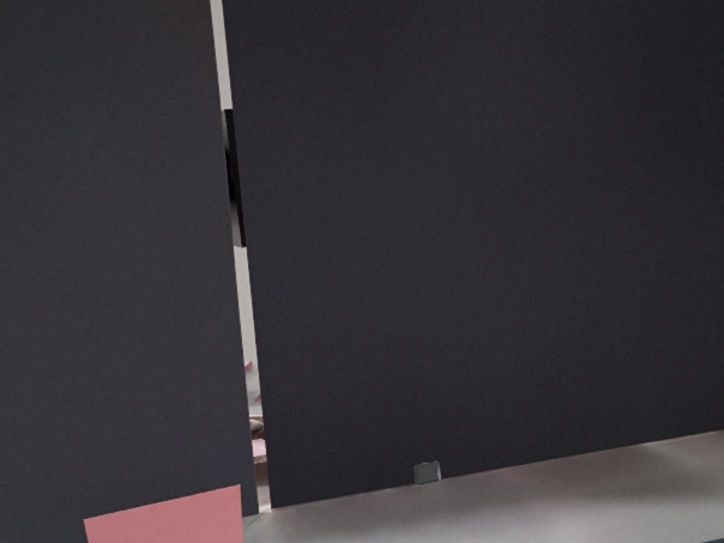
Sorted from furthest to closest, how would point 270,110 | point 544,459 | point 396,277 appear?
point 544,459 → point 396,277 → point 270,110

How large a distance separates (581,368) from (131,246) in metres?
0.456

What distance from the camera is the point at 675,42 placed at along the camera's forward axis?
101.5 centimetres

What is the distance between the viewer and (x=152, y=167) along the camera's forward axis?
3.331 feet

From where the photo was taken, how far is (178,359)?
3.346 feet

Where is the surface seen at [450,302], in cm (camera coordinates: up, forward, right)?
(-3.0, 103.5, 8.4)

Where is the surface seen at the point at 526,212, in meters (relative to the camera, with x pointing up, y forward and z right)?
(0.056, 1.028, 0.157)

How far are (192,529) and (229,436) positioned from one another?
191 millimetres

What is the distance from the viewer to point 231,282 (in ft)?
3.387

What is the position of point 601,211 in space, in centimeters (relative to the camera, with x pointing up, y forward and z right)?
(5.8, 104.3, 23.2)

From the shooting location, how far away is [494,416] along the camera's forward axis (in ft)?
3.528

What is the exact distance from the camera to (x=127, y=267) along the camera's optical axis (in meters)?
1.009

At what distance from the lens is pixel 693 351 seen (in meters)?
1.104

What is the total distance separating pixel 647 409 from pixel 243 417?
413mm

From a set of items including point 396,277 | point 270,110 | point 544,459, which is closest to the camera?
point 270,110

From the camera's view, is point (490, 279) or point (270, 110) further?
point (490, 279)

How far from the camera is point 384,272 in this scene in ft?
3.326

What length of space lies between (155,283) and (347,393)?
8.20 inches

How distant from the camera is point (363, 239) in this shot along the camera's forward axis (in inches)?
39.43

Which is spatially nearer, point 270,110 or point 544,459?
point 270,110

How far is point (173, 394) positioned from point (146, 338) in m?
0.058

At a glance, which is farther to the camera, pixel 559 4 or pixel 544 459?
pixel 544 459

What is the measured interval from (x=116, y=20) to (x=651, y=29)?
49.8 centimetres
